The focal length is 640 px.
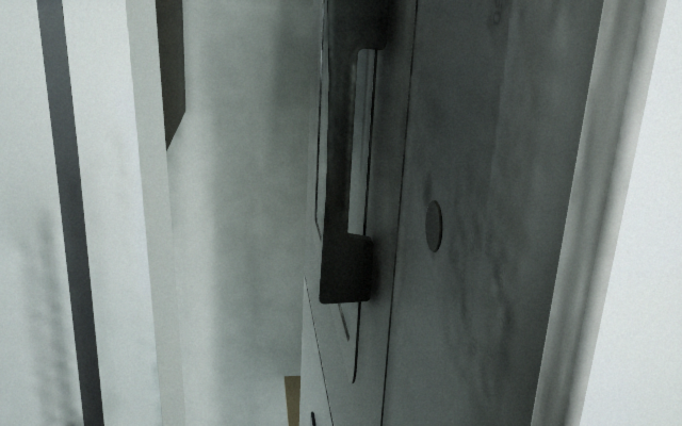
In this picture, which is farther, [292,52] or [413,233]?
[292,52]

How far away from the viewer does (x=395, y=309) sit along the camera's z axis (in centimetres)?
20.6

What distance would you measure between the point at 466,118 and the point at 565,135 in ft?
0.148

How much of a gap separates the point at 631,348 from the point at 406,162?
122 millimetres

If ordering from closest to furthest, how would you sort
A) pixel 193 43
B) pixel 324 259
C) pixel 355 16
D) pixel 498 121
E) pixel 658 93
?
pixel 658 93
pixel 498 121
pixel 355 16
pixel 324 259
pixel 193 43

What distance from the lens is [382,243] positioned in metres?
0.223

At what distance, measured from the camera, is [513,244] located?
11.5 cm

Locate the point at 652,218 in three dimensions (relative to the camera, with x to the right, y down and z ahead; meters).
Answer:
(0.034, 0.001, 0.069)

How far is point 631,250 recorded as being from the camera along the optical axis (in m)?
0.070

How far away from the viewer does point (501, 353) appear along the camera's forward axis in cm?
12.0

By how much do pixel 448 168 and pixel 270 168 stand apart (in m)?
0.623

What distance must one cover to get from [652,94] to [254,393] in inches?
33.74

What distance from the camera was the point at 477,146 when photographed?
0.434 feet

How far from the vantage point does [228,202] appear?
0.771 m

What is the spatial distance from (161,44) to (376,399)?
0.388 meters

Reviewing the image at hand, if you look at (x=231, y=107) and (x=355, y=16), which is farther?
(x=231, y=107)

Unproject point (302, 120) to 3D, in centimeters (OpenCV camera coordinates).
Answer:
(-4.6, -10.8, 74.9)

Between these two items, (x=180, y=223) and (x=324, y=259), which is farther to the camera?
(x=180, y=223)

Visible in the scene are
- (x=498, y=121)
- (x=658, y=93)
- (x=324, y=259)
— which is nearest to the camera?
(x=658, y=93)

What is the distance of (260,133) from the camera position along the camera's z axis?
0.747m

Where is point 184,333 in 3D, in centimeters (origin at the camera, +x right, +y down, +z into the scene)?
(-20.1, 15.6, 82.3)

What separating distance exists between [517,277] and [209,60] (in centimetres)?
65.0

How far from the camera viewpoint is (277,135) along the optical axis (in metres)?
0.751
